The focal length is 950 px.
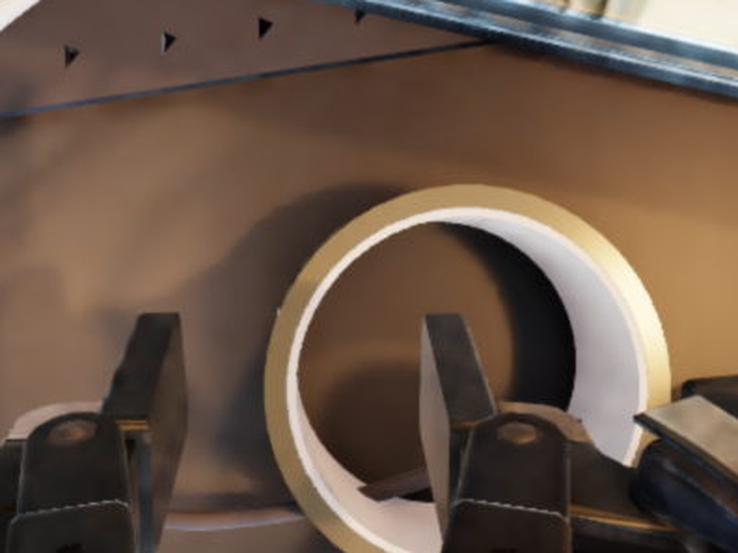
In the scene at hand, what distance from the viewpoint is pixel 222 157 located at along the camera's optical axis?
0.252 m

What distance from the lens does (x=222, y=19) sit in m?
0.243

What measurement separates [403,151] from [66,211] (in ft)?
0.301

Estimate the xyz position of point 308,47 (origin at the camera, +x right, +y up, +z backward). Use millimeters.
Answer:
(-16, 60, -245)

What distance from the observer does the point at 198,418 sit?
0.833 feet

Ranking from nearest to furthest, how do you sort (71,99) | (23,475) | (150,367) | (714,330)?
(23,475), (150,367), (71,99), (714,330)

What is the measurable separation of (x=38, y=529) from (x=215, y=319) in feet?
0.547

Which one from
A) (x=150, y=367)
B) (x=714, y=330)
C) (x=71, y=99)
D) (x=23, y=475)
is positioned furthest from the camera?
(x=714, y=330)

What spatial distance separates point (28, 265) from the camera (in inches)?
9.81

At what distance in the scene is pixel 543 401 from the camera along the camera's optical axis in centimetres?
26.1

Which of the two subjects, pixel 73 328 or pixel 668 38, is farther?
pixel 73 328

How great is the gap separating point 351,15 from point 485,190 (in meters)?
0.068

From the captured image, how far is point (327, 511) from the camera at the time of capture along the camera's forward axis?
0.209 meters

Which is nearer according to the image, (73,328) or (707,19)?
(707,19)

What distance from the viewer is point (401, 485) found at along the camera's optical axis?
0.798 ft

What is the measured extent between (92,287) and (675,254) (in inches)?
6.22

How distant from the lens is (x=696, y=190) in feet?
0.859

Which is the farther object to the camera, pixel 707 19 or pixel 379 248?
pixel 379 248

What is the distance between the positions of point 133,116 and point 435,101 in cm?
8.1

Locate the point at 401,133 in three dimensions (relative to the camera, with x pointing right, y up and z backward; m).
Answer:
(0.009, 0.039, -0.255)

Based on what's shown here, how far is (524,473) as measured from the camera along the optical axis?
0.107 meters

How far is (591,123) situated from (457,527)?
0.188 m

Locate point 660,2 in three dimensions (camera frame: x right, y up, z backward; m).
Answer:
(0.064, 0.061, -0.211)
